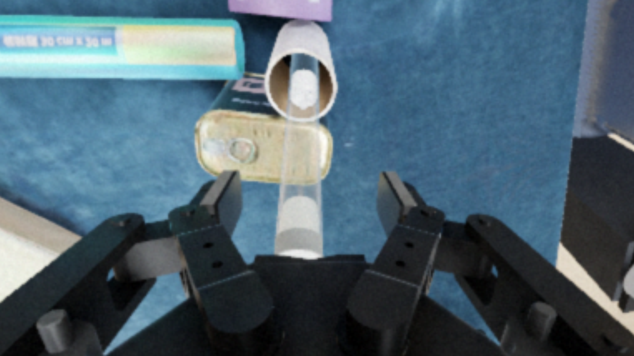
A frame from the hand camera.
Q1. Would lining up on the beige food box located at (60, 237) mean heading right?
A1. Nope.

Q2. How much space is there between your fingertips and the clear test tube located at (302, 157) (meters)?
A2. Approx. 0.018 m.

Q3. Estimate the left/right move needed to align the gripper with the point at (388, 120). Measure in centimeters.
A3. Right 7.7 cm.

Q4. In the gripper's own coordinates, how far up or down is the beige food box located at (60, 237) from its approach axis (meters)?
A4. Down 0.138 m.

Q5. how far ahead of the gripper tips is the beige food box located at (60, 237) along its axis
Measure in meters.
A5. Approx. 0.184 m.

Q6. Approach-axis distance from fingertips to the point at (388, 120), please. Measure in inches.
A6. Approx. 6.9 in.

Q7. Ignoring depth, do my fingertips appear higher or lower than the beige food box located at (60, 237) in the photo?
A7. Higher.

